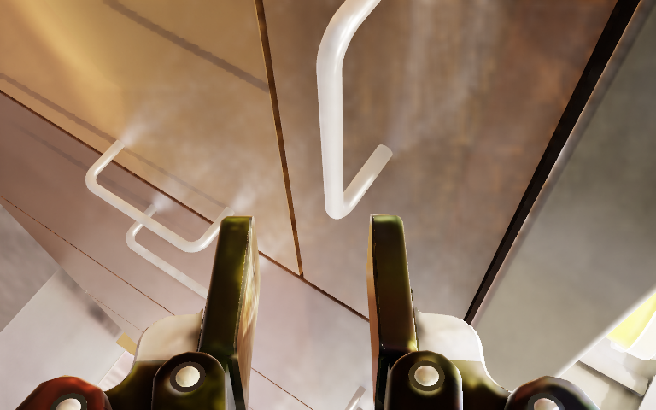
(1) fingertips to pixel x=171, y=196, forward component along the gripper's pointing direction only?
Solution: 26.8 cm
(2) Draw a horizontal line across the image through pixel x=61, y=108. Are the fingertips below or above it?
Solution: below
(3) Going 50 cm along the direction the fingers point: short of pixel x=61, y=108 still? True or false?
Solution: false
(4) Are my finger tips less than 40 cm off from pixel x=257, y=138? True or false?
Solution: true
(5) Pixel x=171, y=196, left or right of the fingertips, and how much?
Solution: left: 11.2 cm
